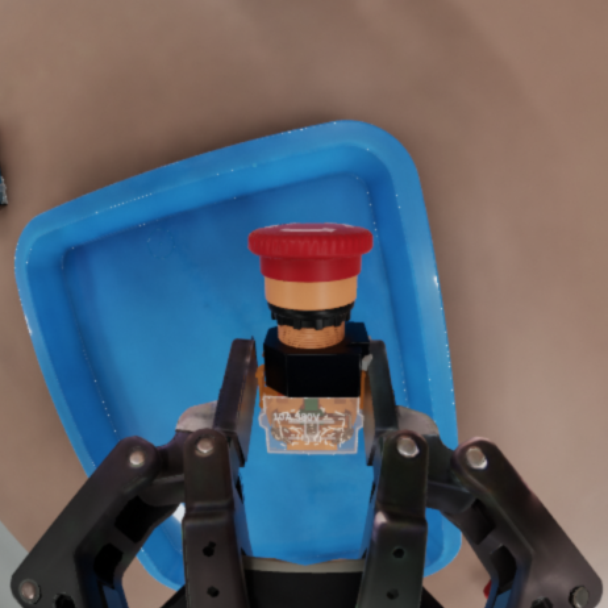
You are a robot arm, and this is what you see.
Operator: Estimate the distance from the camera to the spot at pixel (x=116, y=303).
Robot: 23.0 centimetres.
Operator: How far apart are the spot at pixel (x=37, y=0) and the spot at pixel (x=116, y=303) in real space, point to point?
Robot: 28.6 centimetres.
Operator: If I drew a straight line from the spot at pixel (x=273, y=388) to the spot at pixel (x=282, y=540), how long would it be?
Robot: 22.0 centimetres.
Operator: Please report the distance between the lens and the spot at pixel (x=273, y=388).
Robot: 12.1 centimetres.
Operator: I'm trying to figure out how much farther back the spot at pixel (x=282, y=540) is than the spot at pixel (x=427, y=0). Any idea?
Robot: 8.6 centimetres.
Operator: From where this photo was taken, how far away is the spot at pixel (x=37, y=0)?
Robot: 18.7 centimetres.
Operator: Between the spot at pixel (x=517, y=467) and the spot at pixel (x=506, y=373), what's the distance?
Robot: 9.1 centimetres.
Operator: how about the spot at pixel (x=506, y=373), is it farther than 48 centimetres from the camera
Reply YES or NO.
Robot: NO.
